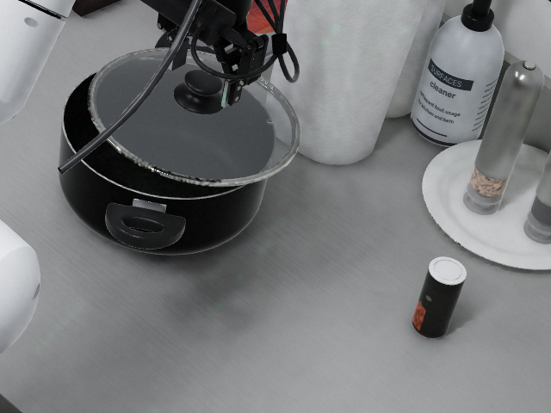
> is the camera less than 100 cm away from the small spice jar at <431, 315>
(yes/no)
No
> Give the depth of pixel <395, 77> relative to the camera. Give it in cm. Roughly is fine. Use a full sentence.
From where the picture was taken, pixel <395, 77> is about 198 cm away.
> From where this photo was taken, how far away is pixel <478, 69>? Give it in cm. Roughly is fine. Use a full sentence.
The camera's distance to pixel <478, 69> comes out to 202 cm.
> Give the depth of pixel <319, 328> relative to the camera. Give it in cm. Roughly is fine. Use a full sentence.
As far as I can tell, pixel <319, 328> is 184 cm from the camera.
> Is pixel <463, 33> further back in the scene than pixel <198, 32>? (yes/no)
Yes
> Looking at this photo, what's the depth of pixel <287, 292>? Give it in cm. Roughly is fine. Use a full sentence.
From the viewpoint of this photo, pixel <287, 292> is 187 cm away.
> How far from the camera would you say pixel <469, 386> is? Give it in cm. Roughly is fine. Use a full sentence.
Pixel <469, 386> lies at roughly 181 cm from the camera.
